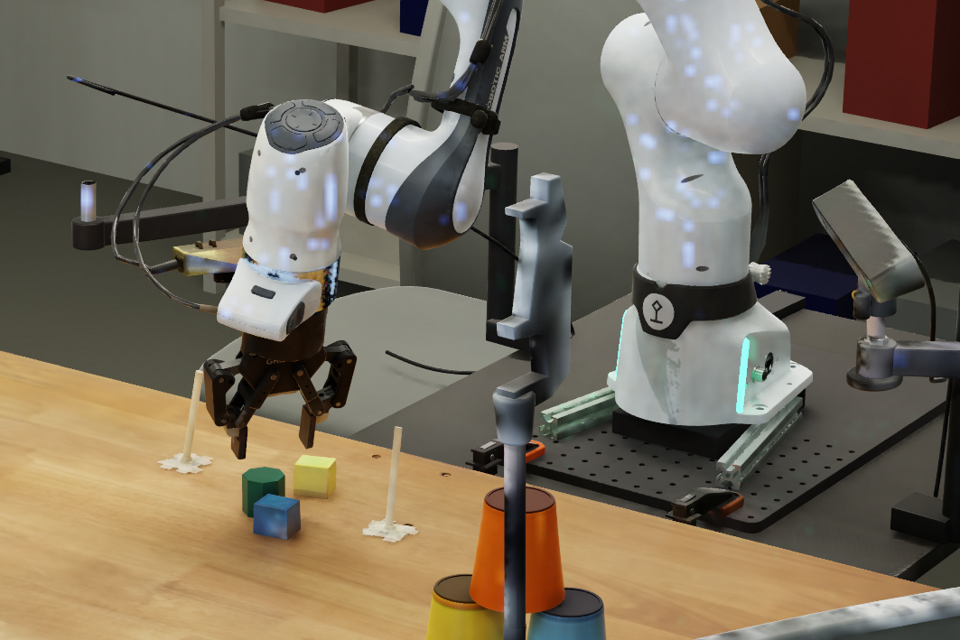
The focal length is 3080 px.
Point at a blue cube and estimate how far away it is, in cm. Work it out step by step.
Pixel: (273, 521)
Edges: (253, 512), (300, 521)
Size in the image = sqrt((300 - 253)^2 + (521 - 512)^2) = 48 px
Actual size ≈ 4.5 cm
Depth = focal length * actual size / size in the image = 3080 * 4.5 / 48 = 288.8 cm
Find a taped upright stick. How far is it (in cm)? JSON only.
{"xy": [375, 528], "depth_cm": 284.2}
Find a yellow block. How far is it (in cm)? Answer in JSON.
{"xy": [308, 475], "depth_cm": 291.6}
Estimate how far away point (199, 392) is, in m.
2.96
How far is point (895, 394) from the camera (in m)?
3.24
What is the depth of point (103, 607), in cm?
267.7
